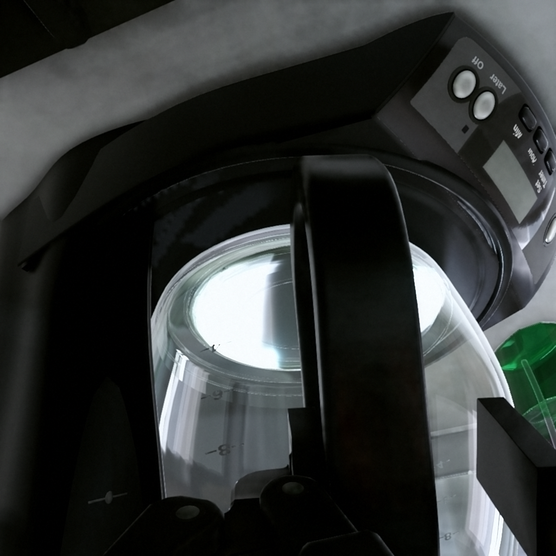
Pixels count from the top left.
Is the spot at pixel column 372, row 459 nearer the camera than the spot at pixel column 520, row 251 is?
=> Yes.
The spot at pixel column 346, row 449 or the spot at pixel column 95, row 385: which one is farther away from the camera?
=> spot at pixel column 95, row 385
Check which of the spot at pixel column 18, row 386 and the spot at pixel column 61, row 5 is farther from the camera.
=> spot at pixel column 18, row 386
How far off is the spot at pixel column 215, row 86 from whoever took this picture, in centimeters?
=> 25.3
